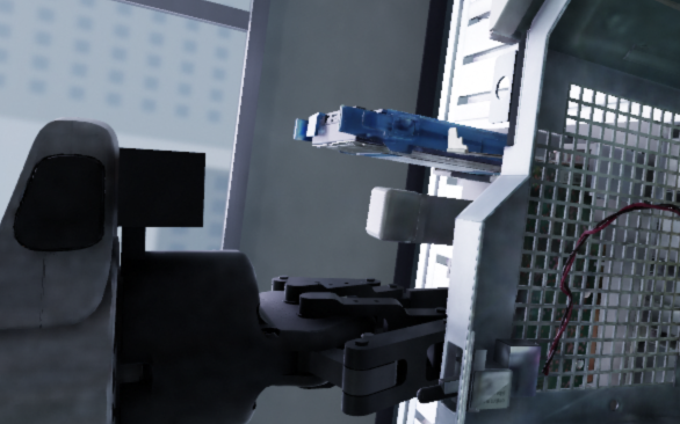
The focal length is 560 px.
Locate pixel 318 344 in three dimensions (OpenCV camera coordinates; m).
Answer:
(-0.007, 0.051, 0.218)

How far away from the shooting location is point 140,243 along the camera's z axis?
0.226 metres

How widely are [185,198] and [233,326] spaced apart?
5.2 cm

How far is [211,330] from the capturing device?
21.2 centimetres

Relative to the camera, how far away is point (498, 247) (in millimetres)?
181

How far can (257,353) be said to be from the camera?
216mm

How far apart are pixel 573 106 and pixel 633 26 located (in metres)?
0.210

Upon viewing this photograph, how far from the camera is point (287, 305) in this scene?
26.3 cm

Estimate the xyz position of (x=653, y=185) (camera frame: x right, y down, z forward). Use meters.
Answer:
(0.124, -0.010, 0.201)

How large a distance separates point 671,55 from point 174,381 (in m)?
0.215

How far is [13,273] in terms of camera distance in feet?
0.628

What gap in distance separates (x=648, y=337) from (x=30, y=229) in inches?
8.73

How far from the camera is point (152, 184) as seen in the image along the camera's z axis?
0.630 feet

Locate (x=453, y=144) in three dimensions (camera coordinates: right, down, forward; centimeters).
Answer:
(5.8, -3.4, 27.5)

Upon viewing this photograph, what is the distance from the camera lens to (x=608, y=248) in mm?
320

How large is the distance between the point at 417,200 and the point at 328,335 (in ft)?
0.370

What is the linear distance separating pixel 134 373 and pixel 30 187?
7.0 cm

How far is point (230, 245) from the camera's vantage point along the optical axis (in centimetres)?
219.7
